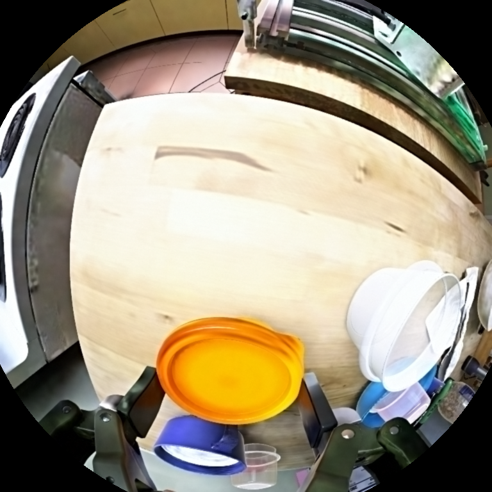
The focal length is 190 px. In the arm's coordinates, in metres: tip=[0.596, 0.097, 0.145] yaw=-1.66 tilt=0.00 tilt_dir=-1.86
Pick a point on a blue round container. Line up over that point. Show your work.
Blue round container: pixel (191, 437)
Spot straight below the gripper: (234, 337)
Error right in the picture ≈ -0.044 m
Error up in the picture ≈ -0.113 m
Picture right, in the arm's axes = (cos(yaw), sin(yaw)) = (cos(-1.66), sin(-1.66)) = (-0.089, -0.996)
Picture up, in the arm's axes = (-sin(yaw), cos(yaw)) = (0.996, -0.089)
Move = error right * picture right + error up * picture up = -0.044 * (-0.089, -0.996) + (-0.113) * (0.996, -0.089) = (-0.109, 0.054) m
Target = tip + move = (0.596, 0.097) + (-0.109, 0.054) = (0.487, 0.151) m
Length of the move = sqrt((-0.109)^2 + 0.054^2) = 0.122 m
Lined up before the move (within 0.02 m)? 0.122 >= 0.02, so no
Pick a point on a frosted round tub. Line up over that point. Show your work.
Frosted round tub: pixel (412, 323)
Spot straight below the gripper: (234, 337)
Error right in the picture ≈ 0.162 m
Error up in the picture ≈ 0.001 m
Picture right, in the arm's axes = (cos(yaw), sin(yaw)) = (cos(-1.66), sin(-1.66)) = (-0.089, -0.996)
Picture up, in the arm's axes = (-sin(yaw), cos(yaw)) = (0.996, -0.089)
Move = error right * picture right + error up * picture up = 0.162 * (-0.089, -0.996) + 0.001 * (0.996, -0.089) = (-0.013, -0.161) m
Target = tip + move = (0.596, 0.097) + (-0.013, -0.161) = (0.583, -0.064) m
Length of the move = sqrt((-0.013)^2 + (-0.161)^2) = 0.162 m
Lined up before the move (within 0.02 m)? 0.162 >= 0.02, so no
